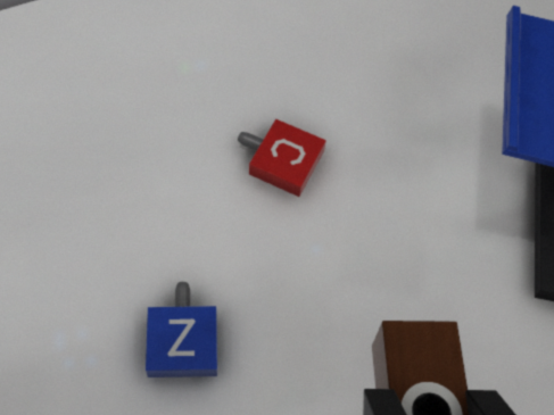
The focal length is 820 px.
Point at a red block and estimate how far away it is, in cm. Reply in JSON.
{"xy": [287, 142], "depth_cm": 34.8}
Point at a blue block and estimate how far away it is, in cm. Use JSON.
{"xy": [190, 334], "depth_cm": 30.2}
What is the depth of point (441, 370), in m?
0.194
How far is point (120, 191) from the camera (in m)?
0.347
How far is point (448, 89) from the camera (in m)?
0.374
